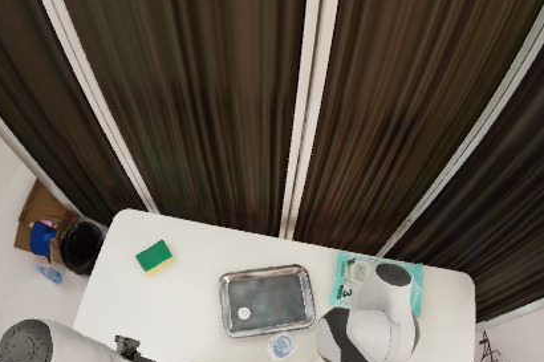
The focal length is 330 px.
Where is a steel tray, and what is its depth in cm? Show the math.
Location: (270, 291)
Edges: (220, 307), (313, 294)
Size in pixels = sqrt((313 - 220)^2 + (307 - 294)^2) = 94 px
True size: about 25.5 cm
Distance = focal length * true size / size in pixels = 330 * 25.5 / 94 = 89.5 cm
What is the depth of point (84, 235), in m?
1.630
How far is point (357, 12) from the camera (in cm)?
46.8
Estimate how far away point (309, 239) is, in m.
1.282
